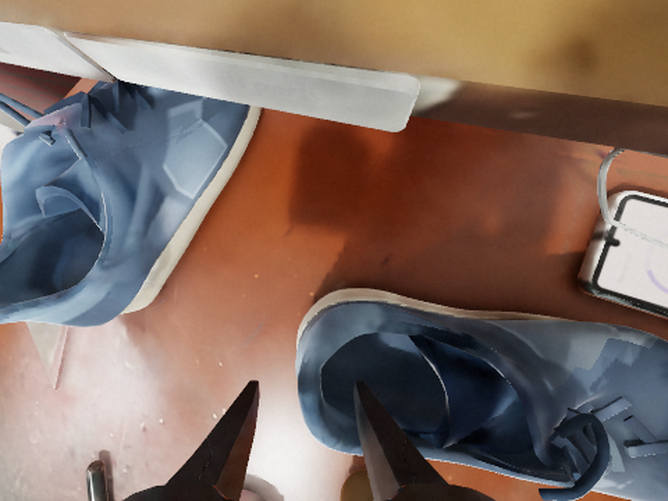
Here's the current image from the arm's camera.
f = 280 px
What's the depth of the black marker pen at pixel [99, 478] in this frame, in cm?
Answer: 23.6 cm
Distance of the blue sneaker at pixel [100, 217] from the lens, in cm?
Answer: 16.9 cm
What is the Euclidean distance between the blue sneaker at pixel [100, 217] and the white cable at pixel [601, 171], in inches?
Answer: 10.8 in
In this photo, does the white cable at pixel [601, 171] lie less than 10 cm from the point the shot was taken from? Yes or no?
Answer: No
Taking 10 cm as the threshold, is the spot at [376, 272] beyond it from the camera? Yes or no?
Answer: Yes
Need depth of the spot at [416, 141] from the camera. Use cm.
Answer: 24.1 cm
